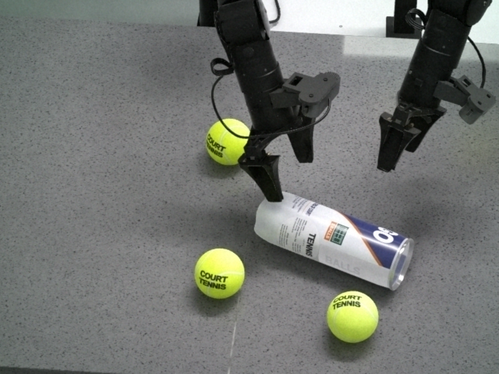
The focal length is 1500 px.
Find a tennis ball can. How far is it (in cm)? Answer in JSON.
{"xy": [319, 244], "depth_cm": 202.3}
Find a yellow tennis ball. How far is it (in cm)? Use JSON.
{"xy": [362, 317], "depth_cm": 194.1}
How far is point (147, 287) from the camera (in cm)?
205.4
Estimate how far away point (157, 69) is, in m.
2.325
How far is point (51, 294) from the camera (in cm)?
205.1
